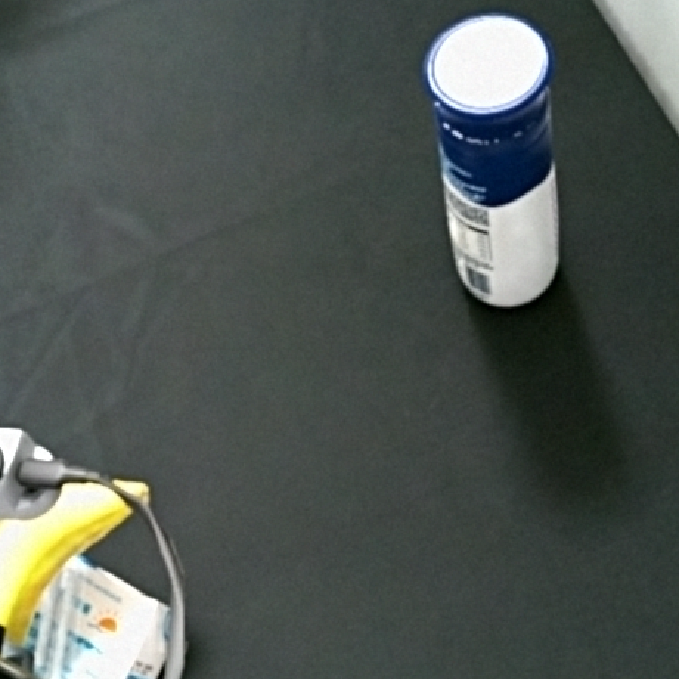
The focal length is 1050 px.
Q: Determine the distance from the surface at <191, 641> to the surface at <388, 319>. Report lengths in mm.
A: About 190 mm.
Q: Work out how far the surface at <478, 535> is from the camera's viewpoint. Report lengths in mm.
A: About 507 mm.
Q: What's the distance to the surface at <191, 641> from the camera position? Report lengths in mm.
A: About 511 mm.
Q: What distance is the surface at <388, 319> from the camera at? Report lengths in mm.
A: About 559 mm.
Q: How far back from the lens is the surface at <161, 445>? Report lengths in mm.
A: About 555 mm.
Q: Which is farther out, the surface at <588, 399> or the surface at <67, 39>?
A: The surface at <67, 39>.
